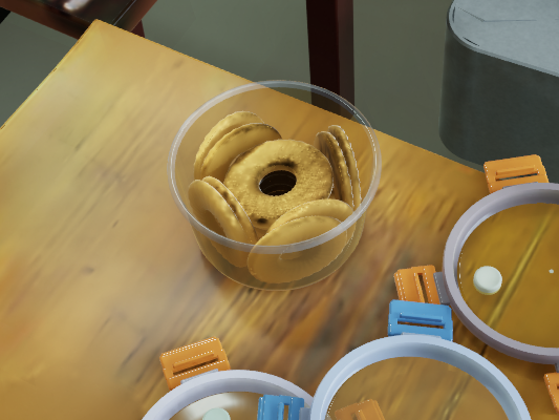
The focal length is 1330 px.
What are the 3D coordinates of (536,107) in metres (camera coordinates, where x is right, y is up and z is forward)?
(0.271, 0.108, 1.405)

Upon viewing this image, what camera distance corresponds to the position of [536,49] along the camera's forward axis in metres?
1.375

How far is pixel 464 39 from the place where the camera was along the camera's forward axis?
1.386m

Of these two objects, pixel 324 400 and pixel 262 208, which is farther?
pixel 262 208

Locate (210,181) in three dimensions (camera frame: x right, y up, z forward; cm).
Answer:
(-3.9, 1.6, 74.9)

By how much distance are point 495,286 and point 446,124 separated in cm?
77.5

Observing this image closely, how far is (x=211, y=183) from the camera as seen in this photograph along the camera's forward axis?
74.7 cm

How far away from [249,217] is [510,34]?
72.2 cm

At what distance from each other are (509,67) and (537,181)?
0.597 m

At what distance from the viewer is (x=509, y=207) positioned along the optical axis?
0.790 metres

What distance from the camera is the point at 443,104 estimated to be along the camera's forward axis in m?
1.499

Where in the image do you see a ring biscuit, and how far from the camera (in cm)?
[235, 204], 73.6 cm

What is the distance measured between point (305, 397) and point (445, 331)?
0.286ft

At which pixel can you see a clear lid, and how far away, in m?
(554,244), 0.771 m

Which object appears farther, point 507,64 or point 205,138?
point 507,64

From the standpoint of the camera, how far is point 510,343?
2.382 ft

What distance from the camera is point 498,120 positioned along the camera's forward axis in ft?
4.753

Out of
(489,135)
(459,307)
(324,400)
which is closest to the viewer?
(324,400)

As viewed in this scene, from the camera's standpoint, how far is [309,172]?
75.3cm
